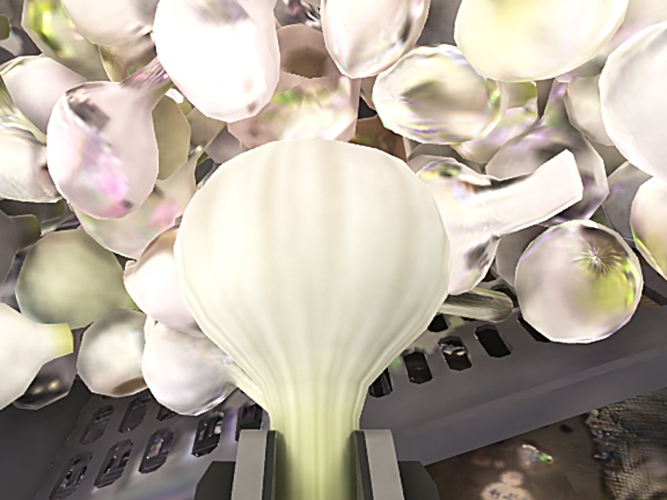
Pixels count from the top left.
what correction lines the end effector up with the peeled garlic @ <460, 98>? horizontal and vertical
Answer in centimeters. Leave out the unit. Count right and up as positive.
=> (+4.8, +4.3)
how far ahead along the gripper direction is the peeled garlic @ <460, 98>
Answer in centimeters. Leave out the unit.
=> 10.8
